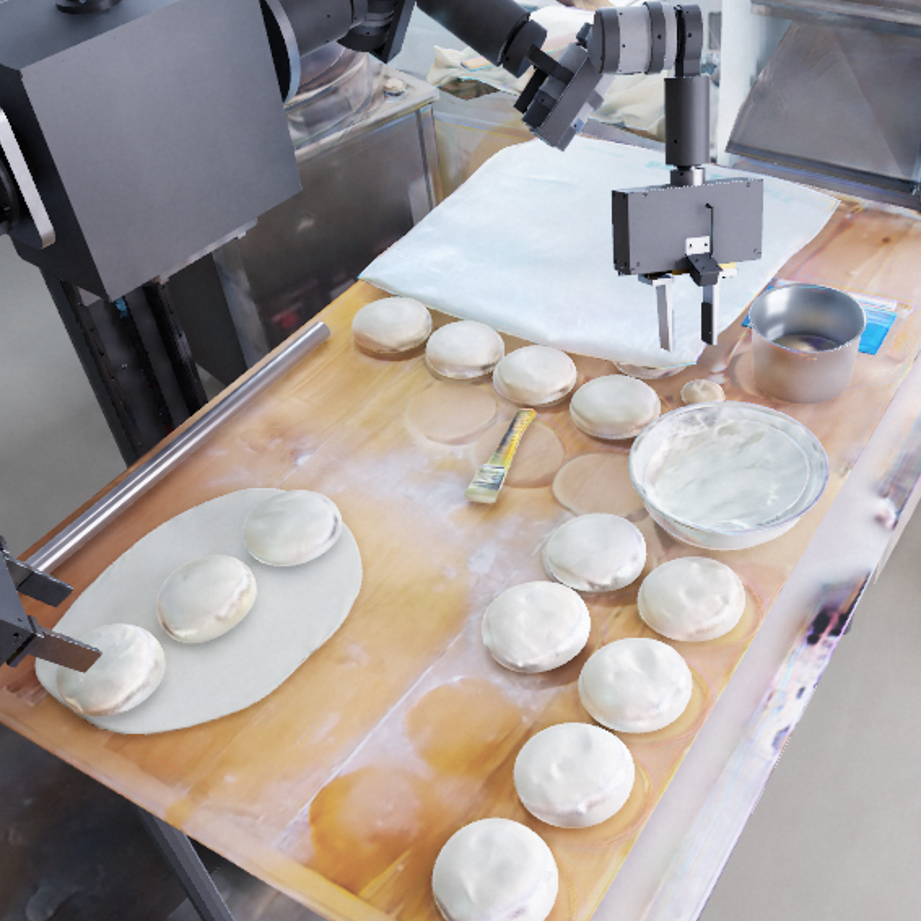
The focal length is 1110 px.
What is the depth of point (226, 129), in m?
1.217
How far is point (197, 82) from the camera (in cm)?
116.4
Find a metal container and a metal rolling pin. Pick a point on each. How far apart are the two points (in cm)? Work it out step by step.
Metal container: at (799, 318), depth ≈ 136.2 cm
Metal rolling pin: at (174, 453), depth ≈ 128.8 cm
Difference across the image ≈ 76.1 cm
Depth difference = 136.2 − 128.8 = 7.4 cm
Distance = √(difference across the image² + depth difference²) = √(76.1² + 7.4²) = 76.5 cm
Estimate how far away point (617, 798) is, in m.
0.934
